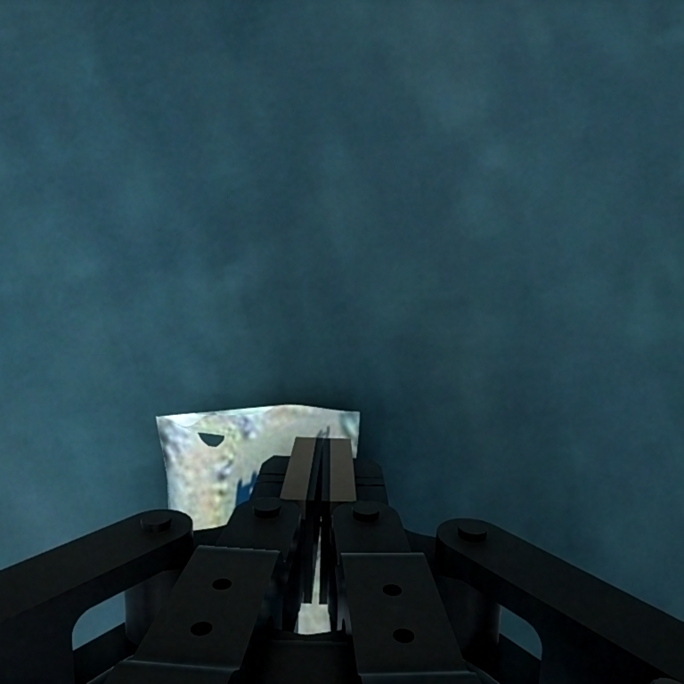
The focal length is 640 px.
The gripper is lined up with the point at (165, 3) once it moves 4.4 cm left and 12.0 cm up.
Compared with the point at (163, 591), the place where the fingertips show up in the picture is higher.
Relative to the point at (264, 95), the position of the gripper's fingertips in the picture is lower.
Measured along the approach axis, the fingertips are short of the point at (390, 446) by 3.0 cm.
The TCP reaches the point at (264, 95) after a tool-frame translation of 1.7 cm left, 9.6 cm up and 4.6 cm forward.
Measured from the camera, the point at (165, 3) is 17.6 cm away.
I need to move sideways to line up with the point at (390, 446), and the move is 1.9 cm right.
